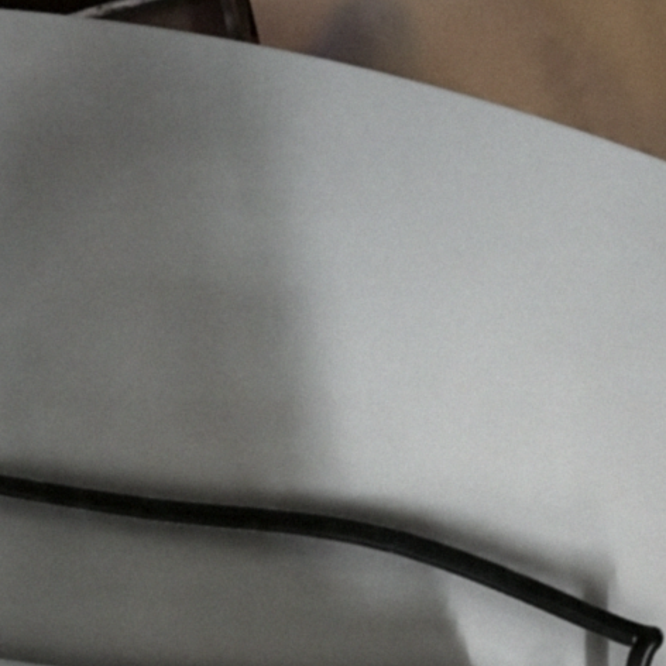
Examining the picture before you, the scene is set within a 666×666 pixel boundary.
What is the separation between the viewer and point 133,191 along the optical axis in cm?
23.3

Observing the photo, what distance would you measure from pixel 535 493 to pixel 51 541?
14.5 cm

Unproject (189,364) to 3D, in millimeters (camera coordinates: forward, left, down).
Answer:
(215, 43, 9)

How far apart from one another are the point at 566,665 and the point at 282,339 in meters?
0.127

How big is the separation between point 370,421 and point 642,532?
8.7cm

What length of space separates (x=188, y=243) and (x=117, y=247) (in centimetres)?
2.4

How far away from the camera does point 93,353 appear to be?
8.57 inches

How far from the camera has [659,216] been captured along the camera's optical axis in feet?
0.721

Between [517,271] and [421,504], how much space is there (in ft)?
0.251

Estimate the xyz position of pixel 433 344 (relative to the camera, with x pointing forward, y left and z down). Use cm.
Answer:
(21.2, -3.0, 0.3)

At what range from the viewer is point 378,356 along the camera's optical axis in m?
0.212

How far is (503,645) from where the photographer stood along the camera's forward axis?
18.6cm

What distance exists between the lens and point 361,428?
206 mm

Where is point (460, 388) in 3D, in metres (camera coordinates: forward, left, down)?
(0.208, -0.037, 0.016)

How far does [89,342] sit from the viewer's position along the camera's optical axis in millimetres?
219

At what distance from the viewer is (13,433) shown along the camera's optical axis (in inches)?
8.34

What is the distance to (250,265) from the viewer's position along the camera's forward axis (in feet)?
0.730
